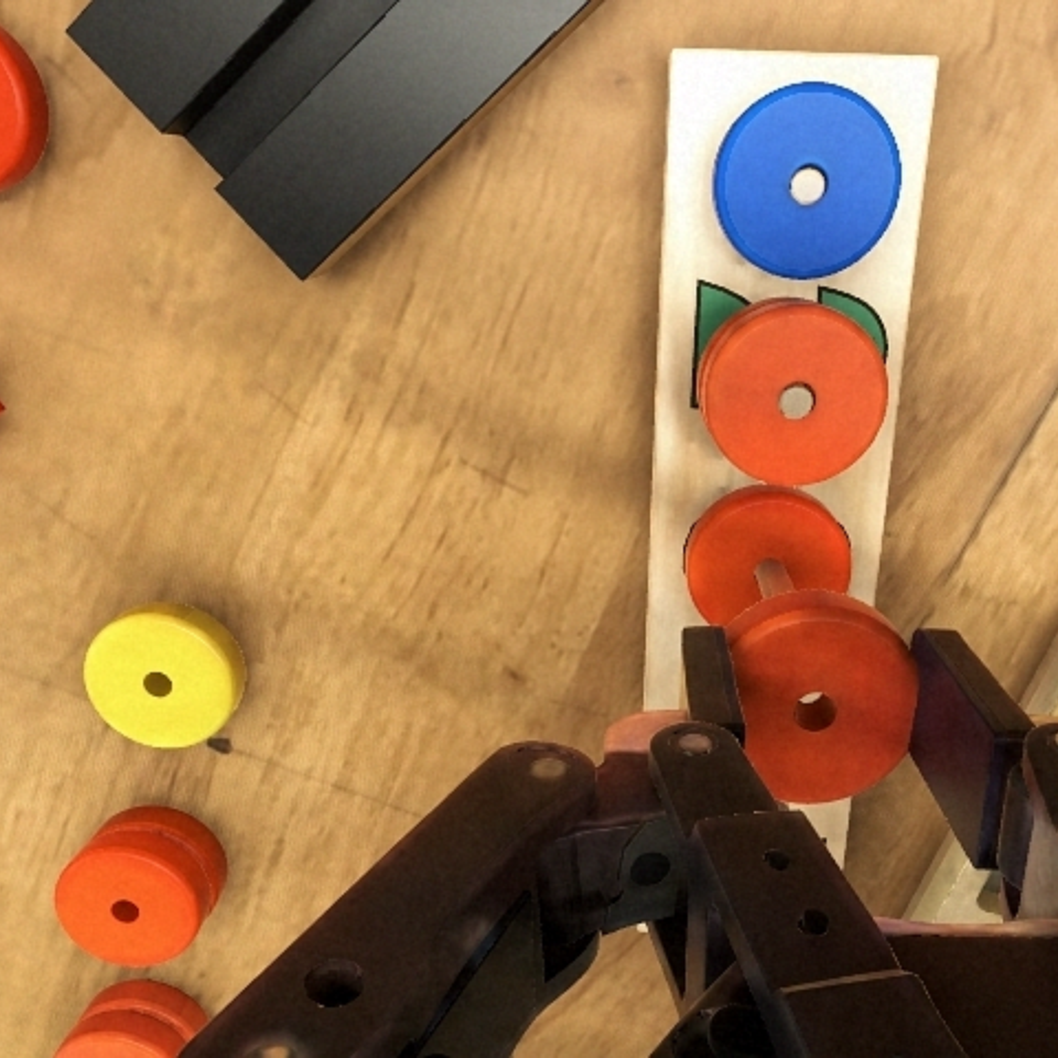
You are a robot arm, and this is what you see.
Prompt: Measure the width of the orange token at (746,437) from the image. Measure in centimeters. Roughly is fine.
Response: 4 centimeters

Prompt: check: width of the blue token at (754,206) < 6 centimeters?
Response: Yes

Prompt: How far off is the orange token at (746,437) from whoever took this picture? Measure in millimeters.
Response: 200 millimeters

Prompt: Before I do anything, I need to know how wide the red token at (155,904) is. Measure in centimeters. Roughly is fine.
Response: 4 centimeters

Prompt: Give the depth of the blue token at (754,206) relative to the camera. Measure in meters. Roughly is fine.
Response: 0.20 meters

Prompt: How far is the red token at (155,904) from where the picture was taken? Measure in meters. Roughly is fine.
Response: 0.25 meters

